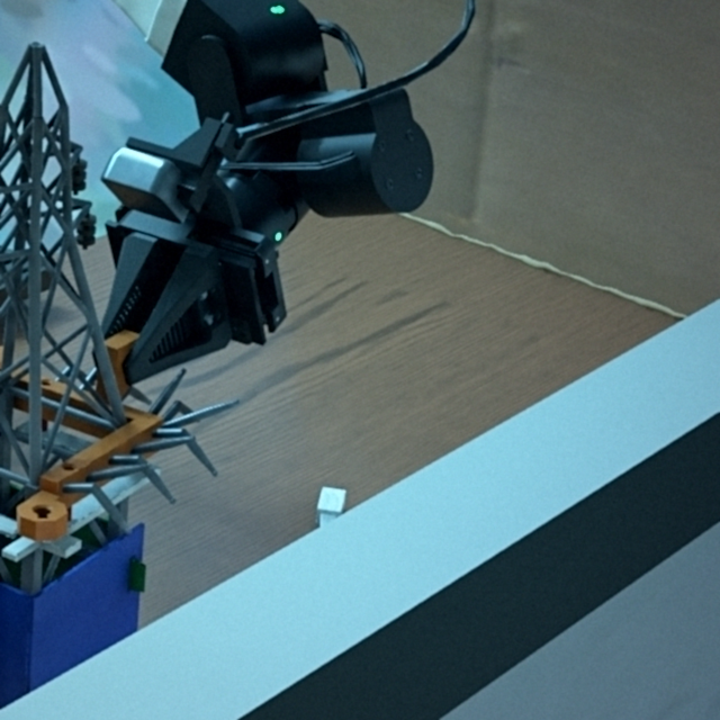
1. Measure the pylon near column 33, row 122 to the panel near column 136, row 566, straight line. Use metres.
0.3
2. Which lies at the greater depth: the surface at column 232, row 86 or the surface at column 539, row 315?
surface at column 539, row 315
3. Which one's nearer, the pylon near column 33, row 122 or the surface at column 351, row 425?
pylon near column 33, row 122
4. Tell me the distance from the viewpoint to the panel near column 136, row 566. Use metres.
1.5
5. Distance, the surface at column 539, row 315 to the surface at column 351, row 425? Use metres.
0.3
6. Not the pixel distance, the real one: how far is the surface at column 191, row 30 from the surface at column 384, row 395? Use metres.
0.5
